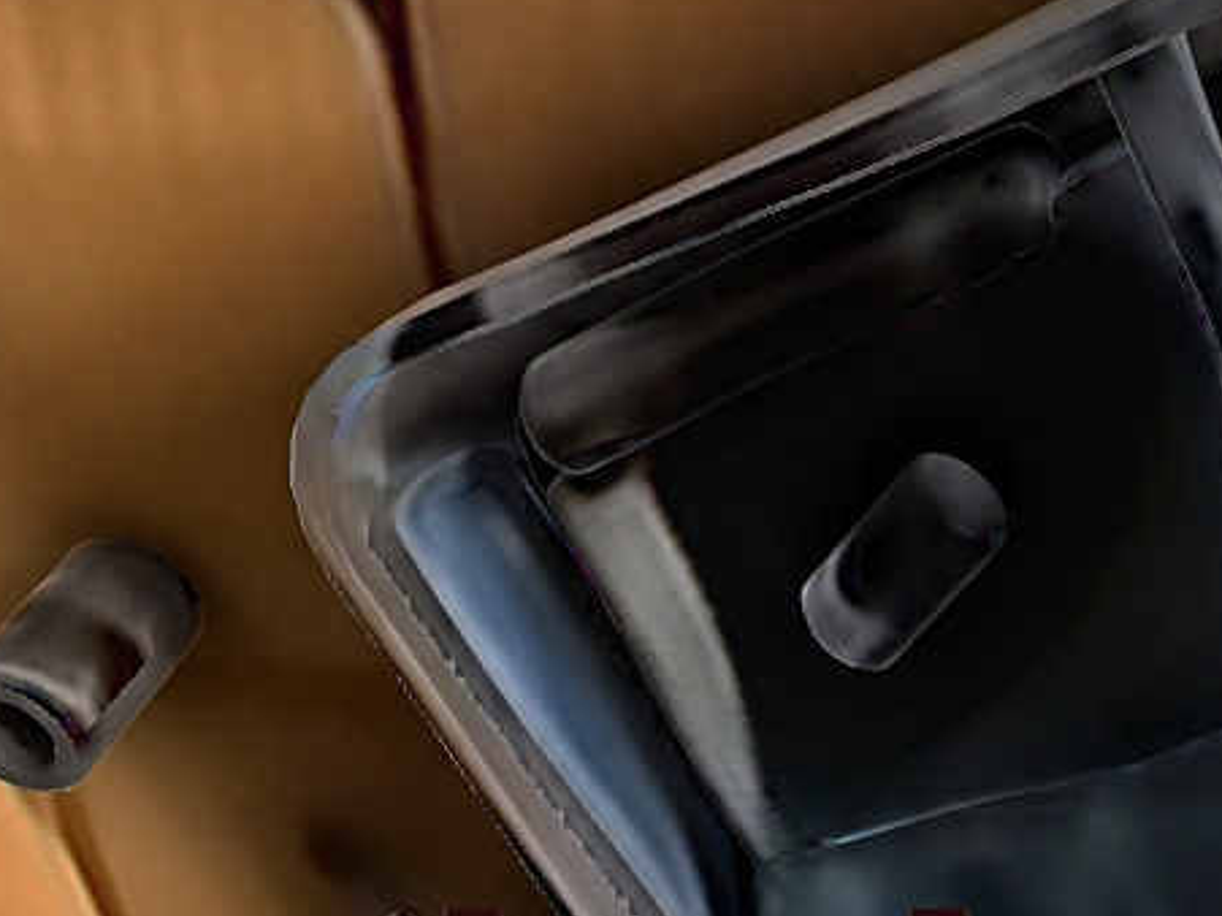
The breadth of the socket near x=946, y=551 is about 1.2cm.
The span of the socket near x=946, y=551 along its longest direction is 2.4cm.
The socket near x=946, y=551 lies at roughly 19.0cm from the camera.
